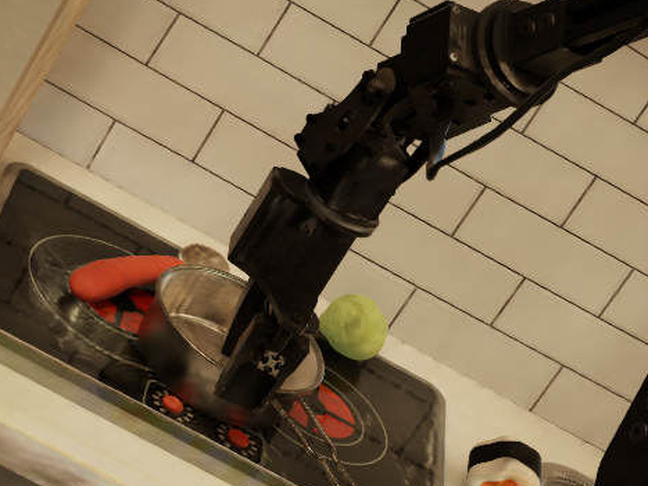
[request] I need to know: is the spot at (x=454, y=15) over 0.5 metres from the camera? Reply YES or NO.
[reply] YES
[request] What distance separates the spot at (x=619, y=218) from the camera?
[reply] 1.29 metres
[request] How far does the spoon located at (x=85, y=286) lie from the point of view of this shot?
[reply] 1.15 metres
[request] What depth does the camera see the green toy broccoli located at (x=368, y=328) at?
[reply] 1.25 metres
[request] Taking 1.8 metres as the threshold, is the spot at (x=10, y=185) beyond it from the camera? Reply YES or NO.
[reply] NO
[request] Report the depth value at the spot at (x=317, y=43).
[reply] 1.25 metres
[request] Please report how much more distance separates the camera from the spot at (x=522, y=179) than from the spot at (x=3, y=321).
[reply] 0.17 metres
